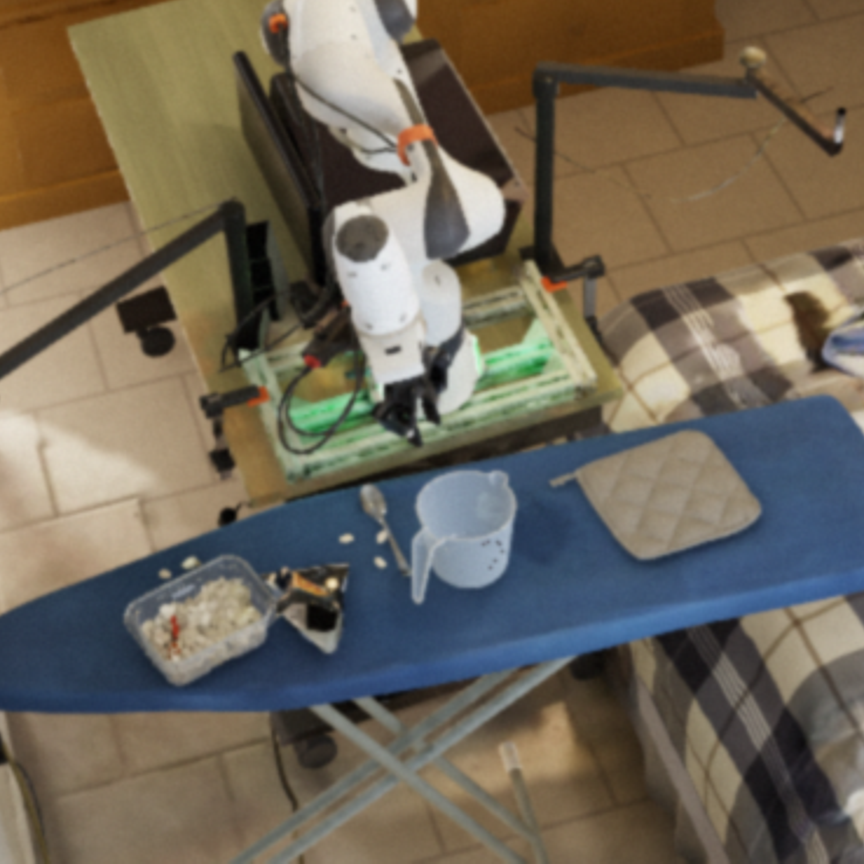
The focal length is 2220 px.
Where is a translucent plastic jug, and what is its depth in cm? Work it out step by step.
Location: (448, 520)
Edge pixels: (463, 470), (463, 587)
Size in pixels = 587 − 470 = 117 px
Physical size ≈ 16.0 cm
Distance = focal length × physical size ÷ size in pixels = 2220 × 16.0 ÷ 117 = 303.6 cm
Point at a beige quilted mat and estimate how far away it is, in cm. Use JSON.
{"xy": [680, 513], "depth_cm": 311.7}
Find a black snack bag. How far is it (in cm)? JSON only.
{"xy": [319, 616], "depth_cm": 303.2}
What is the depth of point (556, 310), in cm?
350.2
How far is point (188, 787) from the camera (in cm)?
391.3
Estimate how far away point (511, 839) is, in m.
3.801
